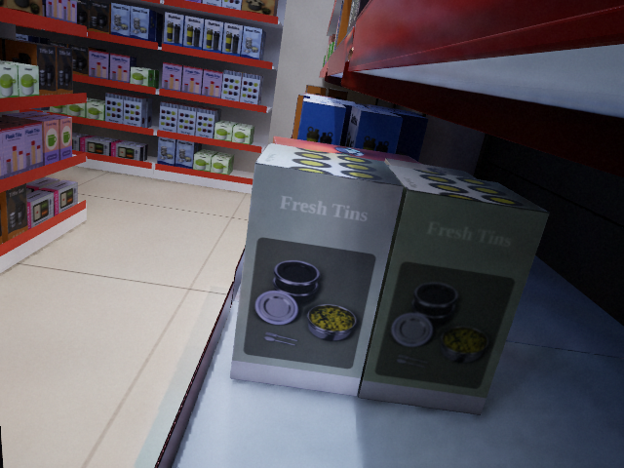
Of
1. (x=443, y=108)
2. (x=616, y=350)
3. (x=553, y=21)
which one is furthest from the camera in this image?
(x=616, y=350)

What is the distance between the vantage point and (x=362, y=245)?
0.414 m

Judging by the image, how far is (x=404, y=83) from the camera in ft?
1.710

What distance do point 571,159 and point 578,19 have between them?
22.04 inches

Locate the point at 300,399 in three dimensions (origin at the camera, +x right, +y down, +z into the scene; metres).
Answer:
(-0.011, 0.162, 0.451)

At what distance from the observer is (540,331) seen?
679 millimetres

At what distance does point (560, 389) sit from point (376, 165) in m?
0.346

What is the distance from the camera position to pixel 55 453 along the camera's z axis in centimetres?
117.9

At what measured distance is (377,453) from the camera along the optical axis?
0.400 metres

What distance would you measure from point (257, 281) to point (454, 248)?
18.2cm

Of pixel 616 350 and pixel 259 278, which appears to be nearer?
pixel 259 278

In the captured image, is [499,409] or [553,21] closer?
[553,21]

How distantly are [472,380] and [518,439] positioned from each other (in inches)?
2.69

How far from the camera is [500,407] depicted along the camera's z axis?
1.612ft

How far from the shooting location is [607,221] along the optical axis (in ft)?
2.711

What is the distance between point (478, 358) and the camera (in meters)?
0.449

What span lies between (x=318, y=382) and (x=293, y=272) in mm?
121

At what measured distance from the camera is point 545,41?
71 mm

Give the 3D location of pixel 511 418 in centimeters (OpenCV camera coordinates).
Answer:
(20.6, 19.1, 47.6)

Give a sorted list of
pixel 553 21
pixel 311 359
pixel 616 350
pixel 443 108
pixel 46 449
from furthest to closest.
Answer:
pixel 46 449, pixel 616 350, pixel 443 108, pixel 311 359, pixel 553 21

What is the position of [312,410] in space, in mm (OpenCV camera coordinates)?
(0, 169, 438)

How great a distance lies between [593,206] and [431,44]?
2.890ft

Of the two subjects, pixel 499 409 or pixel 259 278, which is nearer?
pixel 259 278
